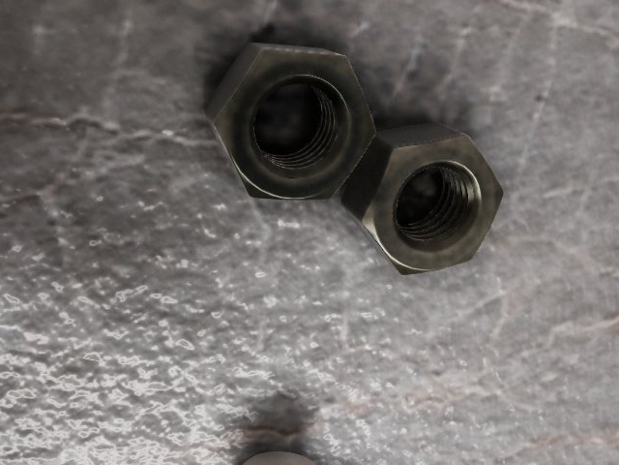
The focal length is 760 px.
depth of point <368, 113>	10.8 cm
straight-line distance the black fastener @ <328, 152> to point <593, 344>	7.4 cm
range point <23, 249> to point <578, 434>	11.4 cm
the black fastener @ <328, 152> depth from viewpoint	10.9 cm
